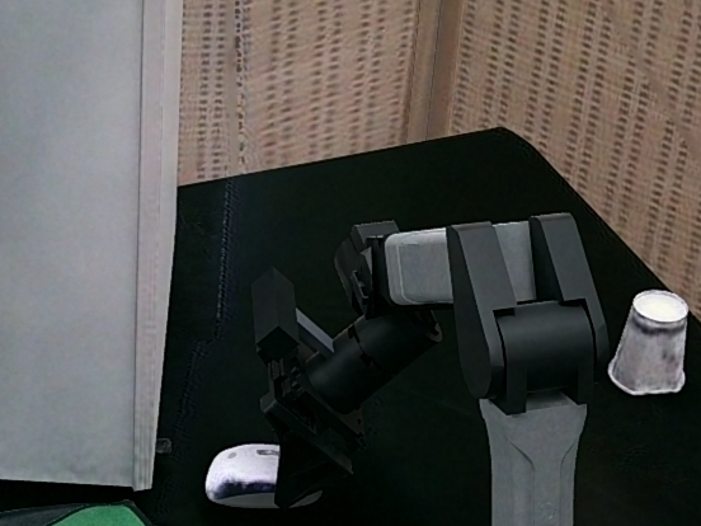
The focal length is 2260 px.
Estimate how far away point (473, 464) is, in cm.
205.2
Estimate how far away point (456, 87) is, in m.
2.85
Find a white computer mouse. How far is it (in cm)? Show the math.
Position in the image: (249, 474)
Endpoints: (242, 446), (242, 507)
Size in pixels = 507 - 446 = 61 px
Physical size ≈ 5.4 cm
Distance = focal length · physical size / size in pixels = 2260 · 5.4 / 61 = 200.1 cm
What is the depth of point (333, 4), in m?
2.77
